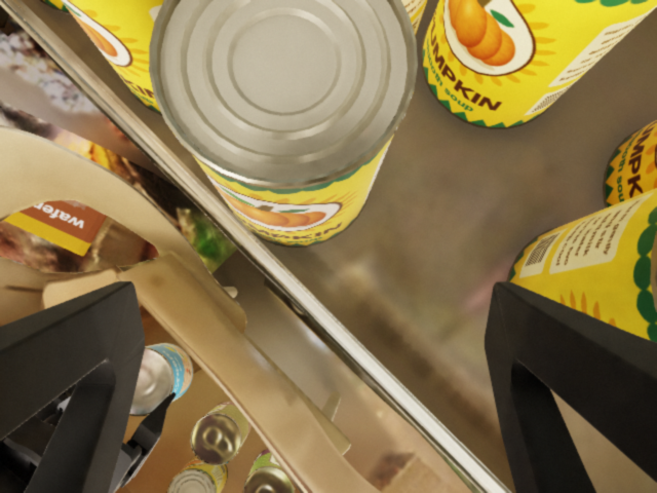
Work out how far pixel 88,491 is from pixel 107,291. Use centimeters. Tell me briefly. Answer: ~2.9 cm
distance from camera to pixel 523,41 in centimeters? Tell me briefly. Answer: 14.8 cm.
How much distance separates the camera from pixel 88,491 in centimeters? Answer in a sentence. Answer: The depth is 8.2 cm.
Tell me the distance from the camera to pixel 249,43. Use centimeters. Tell me briefly. Answer: Around 11.8 cm.
Would you say pixel 107,291 or pixel 317,142 is farther from the camera? Answer in a sentence. Answer: That's pixel 317,142.
What's the length of the vector from pixel 631,231 to pixel 249,43 in centimeters? Tell me briefly. Answer: approx 9.2 cm
distance from camera to pixel 631,231 in centimeters? Answer in a sentence. Answer: The depth is 12.4 cm.
